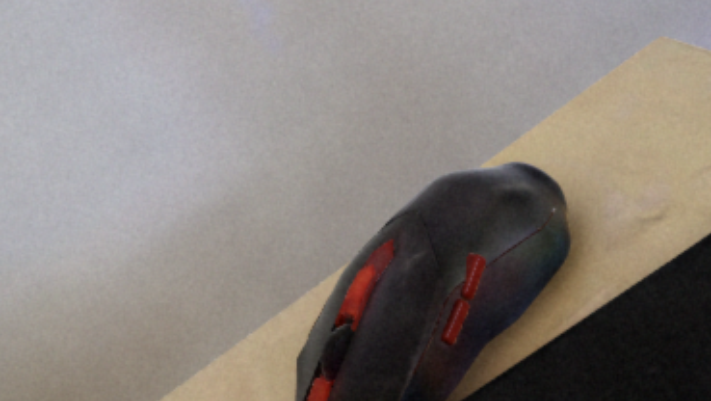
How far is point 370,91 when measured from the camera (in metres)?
0.710

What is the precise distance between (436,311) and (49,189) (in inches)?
19.72

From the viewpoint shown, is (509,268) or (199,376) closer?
(509,268)

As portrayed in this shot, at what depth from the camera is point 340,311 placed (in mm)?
292

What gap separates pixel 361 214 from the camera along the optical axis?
2.441ft

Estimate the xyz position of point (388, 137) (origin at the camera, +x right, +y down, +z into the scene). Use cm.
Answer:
(2.7, -5.1, 72.5)

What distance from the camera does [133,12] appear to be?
660 mm

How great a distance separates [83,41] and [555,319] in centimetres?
49.1

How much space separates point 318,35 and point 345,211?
0.147 meters

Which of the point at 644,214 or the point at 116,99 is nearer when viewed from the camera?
the point at 644,214

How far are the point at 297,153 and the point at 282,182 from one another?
27 mm

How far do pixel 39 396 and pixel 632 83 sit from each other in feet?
1.902

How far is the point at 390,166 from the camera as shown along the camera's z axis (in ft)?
2.407

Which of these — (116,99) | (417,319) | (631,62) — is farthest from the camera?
(116,99)

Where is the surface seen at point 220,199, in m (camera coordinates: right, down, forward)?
(-0.108, -0.001, 0.720)

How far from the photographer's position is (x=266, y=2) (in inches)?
26.50

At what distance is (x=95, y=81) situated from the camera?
0.672 meters

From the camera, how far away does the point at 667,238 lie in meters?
0.273

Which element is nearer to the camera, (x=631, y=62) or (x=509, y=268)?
(x=509, y=268)

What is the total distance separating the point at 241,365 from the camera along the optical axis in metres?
0.377

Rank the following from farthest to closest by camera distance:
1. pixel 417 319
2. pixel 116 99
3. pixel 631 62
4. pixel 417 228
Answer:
1. pixel 116 99
2. pixel 631 62
3. pixel 417 228
4. pixel 417 319

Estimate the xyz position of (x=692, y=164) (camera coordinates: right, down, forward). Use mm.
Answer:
(111, -12, 294)

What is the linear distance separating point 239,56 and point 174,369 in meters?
0.272
